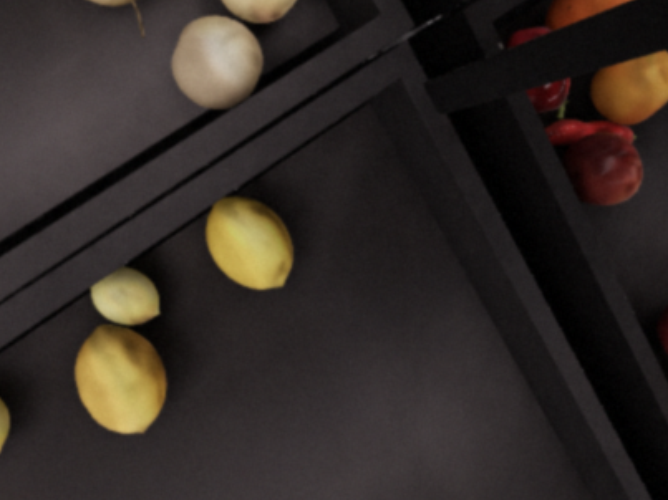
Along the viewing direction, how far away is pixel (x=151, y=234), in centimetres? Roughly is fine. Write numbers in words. Forty-four centimetres.
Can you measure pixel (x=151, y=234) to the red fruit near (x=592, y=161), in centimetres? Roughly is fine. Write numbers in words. Forty-six centimetres.
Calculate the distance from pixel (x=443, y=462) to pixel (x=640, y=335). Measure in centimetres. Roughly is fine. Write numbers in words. Twenty-six centimetres.
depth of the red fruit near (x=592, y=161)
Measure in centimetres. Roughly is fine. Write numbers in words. Sixty-four centimetres.
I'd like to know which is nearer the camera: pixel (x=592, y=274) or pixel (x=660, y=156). Pixel (x=592, y=274).
